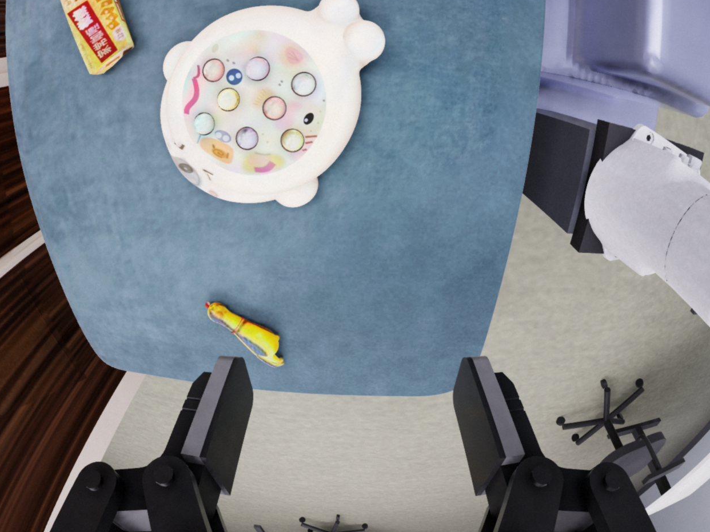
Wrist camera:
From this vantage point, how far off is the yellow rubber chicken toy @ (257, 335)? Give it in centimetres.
46.3 centimeters
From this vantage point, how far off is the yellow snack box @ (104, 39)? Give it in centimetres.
26.4 centimeters
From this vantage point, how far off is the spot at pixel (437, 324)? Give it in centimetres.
48.3 centimeters
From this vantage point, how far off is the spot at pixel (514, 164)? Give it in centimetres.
36.4 centimeters
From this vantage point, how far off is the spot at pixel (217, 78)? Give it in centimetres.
27.9 centimeters
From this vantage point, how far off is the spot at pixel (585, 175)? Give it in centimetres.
36.6 centimeters
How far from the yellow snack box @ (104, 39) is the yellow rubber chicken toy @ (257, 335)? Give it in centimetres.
42.6 centimeters
